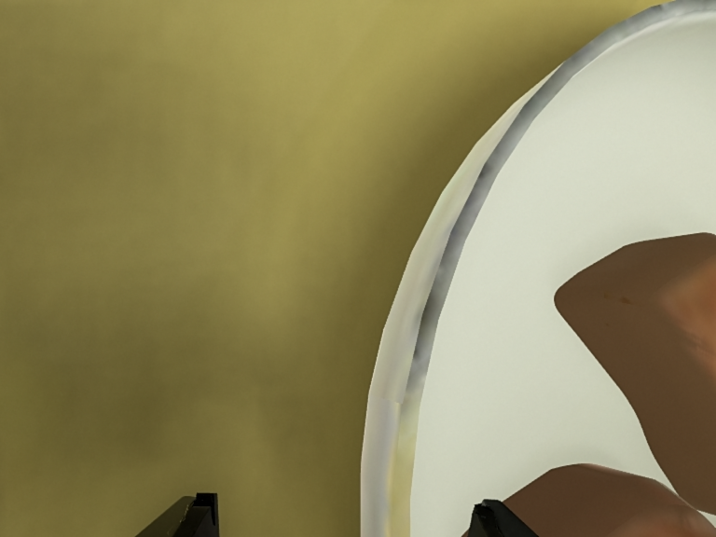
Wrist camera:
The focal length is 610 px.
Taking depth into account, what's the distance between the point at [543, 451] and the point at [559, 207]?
about 5.7 centimetres

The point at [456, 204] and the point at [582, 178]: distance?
about 6.3 centimetres

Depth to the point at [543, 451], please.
about 13.8 centimetres

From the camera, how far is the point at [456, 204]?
about 10.1 centimetres

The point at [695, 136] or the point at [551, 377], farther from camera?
the point at [695, 136]

